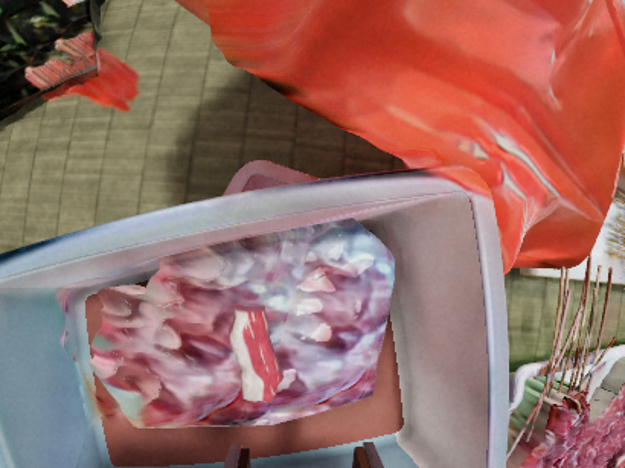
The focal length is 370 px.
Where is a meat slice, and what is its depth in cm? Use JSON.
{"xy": [247, 336], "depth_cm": 18.5}
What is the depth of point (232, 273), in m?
0.181
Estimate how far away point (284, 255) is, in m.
0.184
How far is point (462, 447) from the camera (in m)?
0.161
